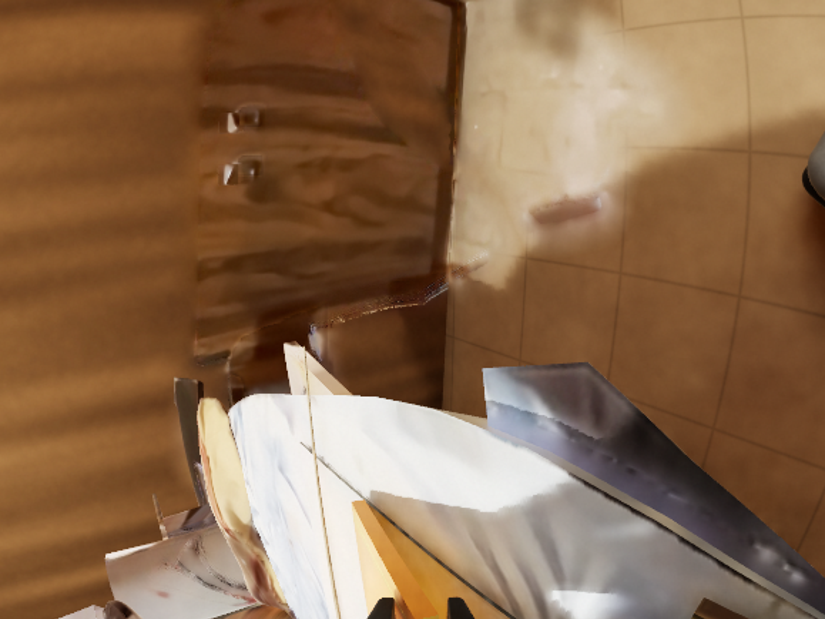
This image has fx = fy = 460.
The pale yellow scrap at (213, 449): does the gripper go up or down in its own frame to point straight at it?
The gripper should go down.
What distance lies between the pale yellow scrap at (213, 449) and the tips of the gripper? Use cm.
32 cm, roughly.
